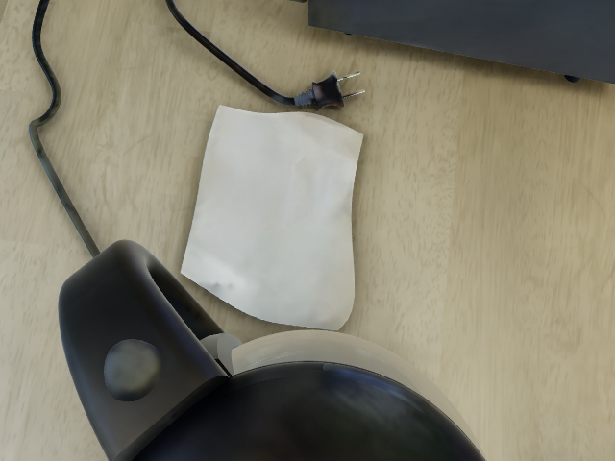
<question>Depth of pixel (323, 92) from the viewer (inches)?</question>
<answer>15.3</answer>
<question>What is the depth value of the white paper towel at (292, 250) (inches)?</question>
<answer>14.2</answer>
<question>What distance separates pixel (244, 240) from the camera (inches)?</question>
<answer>14.0</answer>
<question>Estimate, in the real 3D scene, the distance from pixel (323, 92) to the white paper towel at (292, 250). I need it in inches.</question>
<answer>4.5</answer>
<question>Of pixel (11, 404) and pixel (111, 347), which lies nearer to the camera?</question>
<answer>pixel (111, 347)</answer>
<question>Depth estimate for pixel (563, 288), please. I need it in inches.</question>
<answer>14.4</answer>
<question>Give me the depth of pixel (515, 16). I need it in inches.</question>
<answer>13.3</answer>
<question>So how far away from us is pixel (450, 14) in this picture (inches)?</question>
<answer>13.8</answer>
